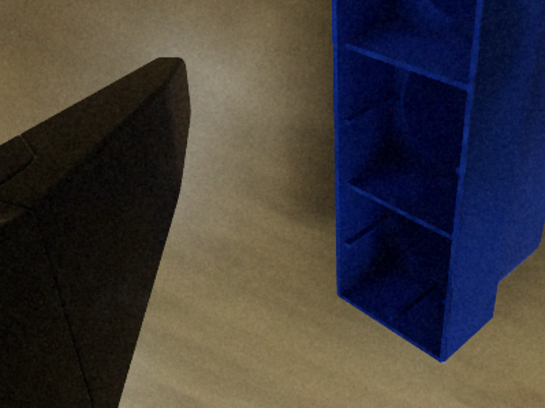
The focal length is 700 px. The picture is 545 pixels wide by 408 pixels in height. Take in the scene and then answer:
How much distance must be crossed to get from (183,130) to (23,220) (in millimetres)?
48

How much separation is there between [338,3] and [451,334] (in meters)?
0.071

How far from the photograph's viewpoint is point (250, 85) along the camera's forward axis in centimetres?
16.7

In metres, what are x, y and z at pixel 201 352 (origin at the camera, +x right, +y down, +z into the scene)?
(-0.023, 0.048, 0.227)

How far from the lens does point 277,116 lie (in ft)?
0.561

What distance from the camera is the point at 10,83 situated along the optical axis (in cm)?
17.8

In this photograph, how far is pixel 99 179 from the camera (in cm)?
7.7

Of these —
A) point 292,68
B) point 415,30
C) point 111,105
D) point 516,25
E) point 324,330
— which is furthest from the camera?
point 324,330

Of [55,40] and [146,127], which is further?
[55,40]

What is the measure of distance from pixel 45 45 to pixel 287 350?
11.4 centimetres

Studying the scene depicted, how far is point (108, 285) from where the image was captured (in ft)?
0.270

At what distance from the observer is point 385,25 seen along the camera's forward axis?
0.137 m

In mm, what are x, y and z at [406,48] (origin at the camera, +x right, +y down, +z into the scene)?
(25, -29, 128)

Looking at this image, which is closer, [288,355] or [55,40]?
[55,40]

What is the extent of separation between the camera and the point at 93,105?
88 millimetres

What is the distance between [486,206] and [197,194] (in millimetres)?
84

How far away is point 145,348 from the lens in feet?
0.754
